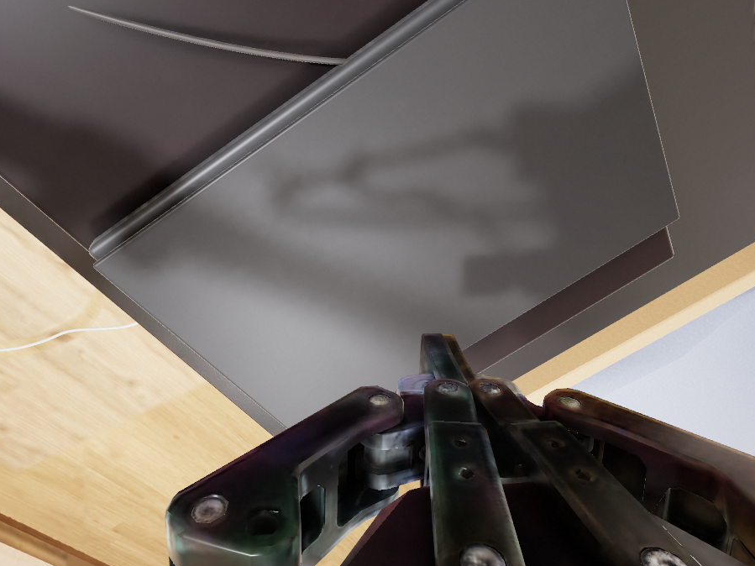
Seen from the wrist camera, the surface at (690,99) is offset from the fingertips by 11.1 inches right.
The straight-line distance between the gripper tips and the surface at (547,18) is 8.1 inches.
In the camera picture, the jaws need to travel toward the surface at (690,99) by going up.
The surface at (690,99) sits 16.8 inches from the camera.
